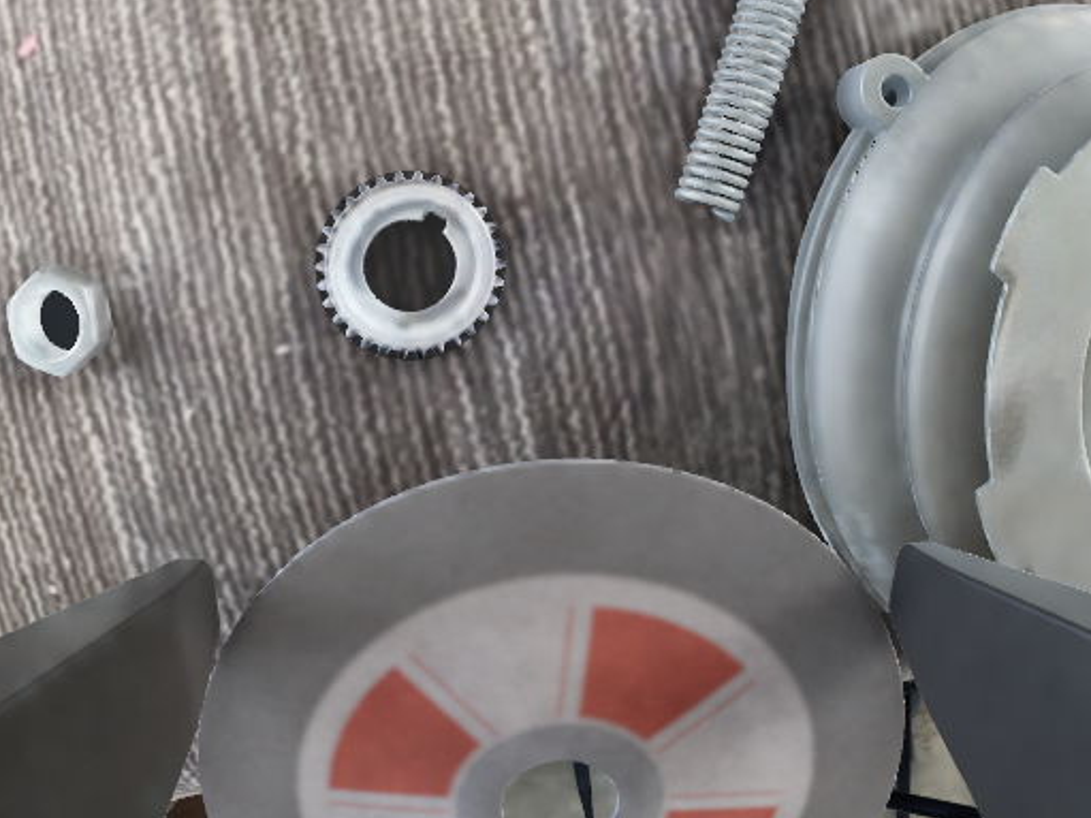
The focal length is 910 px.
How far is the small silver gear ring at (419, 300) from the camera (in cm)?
16.6
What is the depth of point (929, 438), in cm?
13.9
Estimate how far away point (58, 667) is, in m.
0.068
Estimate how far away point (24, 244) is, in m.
0.165
